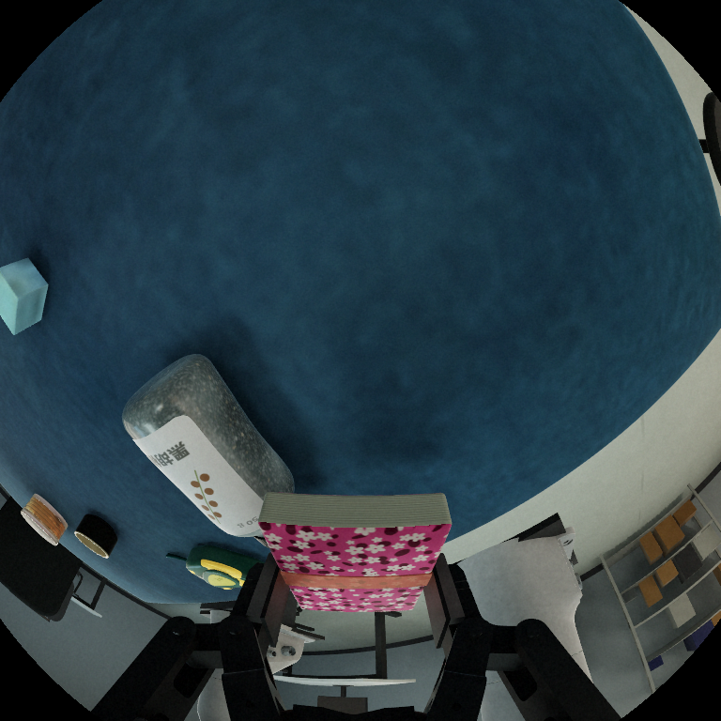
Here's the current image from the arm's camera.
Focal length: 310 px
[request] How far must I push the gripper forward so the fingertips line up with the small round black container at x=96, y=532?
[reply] 11.3 cm
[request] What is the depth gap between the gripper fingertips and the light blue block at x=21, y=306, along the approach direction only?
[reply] 2.0 cm
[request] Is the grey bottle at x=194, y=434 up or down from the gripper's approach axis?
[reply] Up
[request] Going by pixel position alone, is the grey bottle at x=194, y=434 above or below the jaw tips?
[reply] Above
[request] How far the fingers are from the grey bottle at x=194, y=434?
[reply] 9.2 cm
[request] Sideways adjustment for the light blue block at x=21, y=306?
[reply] Left: 22.4 cm
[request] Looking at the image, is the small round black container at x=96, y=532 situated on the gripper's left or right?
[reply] Left
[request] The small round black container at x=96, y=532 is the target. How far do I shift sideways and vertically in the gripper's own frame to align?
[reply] Left: 33.2 cm, then down: 14.4 cm
